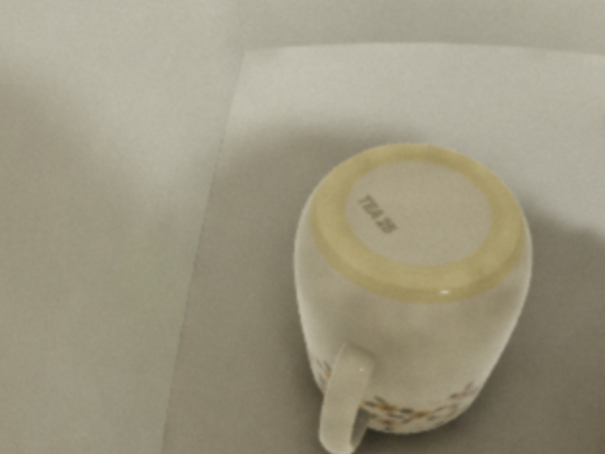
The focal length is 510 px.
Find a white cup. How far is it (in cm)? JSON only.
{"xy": [367, 266], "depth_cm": 10.6}
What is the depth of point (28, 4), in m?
0.083
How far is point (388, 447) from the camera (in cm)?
15.2
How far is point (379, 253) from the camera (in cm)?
11.0
